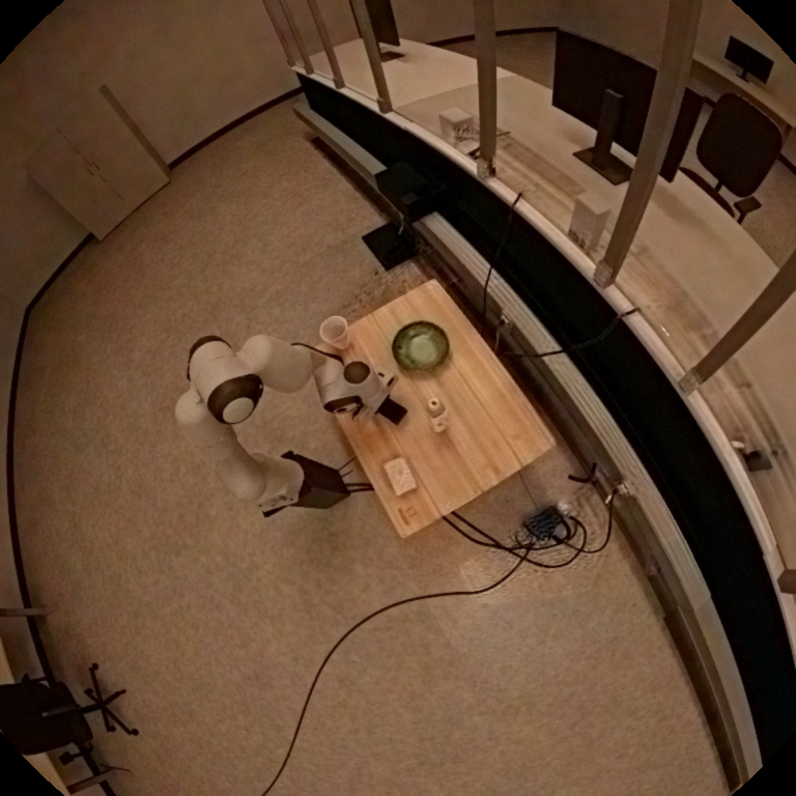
Input: What's the length of the vector from the translucent white cup @ <335, 331> to the green bowl @ <416, 340>?
Output: 0.31 m
Input: will need to grip the green bowl, how wide is it
Output: 0.21 m
Input: camera to the translucent white cup @ <335, 331> distance pls
Output: 1.33 m
Input: How far away from the viewer does the green bowl sit?
Output: 1.30 m
